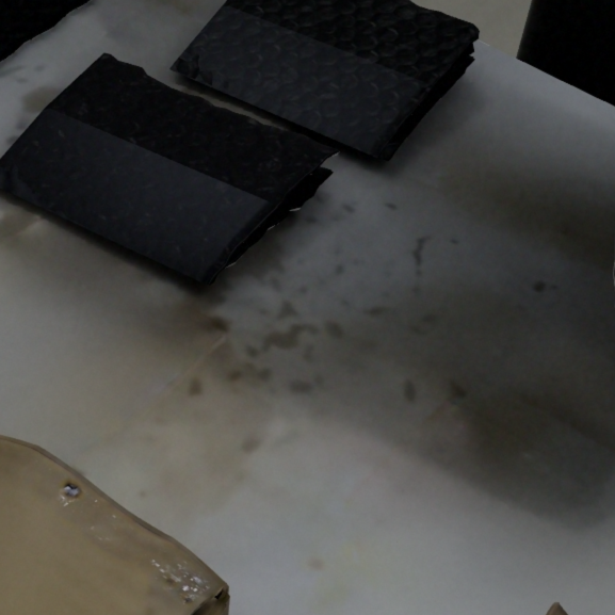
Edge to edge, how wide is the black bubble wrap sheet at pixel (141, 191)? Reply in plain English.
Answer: I'd say 5.3in.
